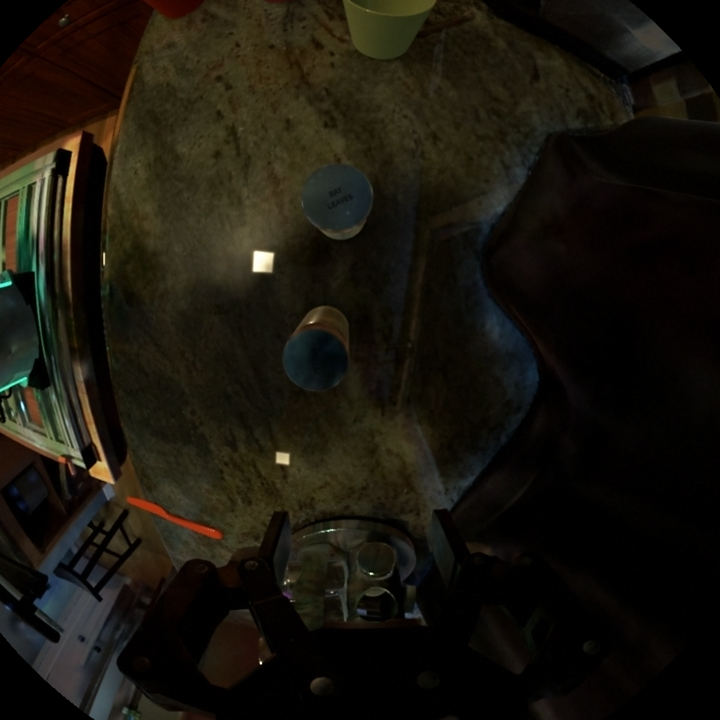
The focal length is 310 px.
Question: Please estimate how far the orange knife seen at column 134, row 501 lies from the spice jar seen at column 325, row 363. (Unit: m) Return JSON.
Answer: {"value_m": 0.436}

Question: The spice jar seen at column 325, row 363 — depth, in m? Return JSON.
Answer: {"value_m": 0.201}

Question: depth from camera for the orange knife seen at column 134, row 501
(Unit: m) Return JSON.
Answer: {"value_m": 0.364}

Question: What is the depth value of the yellow cup seen at column 377, row 9, in m? Return JSON.
Answer: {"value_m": 0.156}

Question: Distance of the spot at column 363, row 551 from the lens, in m? Return JSON.
Answer: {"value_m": 0.314}

Question: what is distance of the spot at column 595, row 558 to the camera
(Unit: m) Return JSON.
Answer: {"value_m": 0.190}

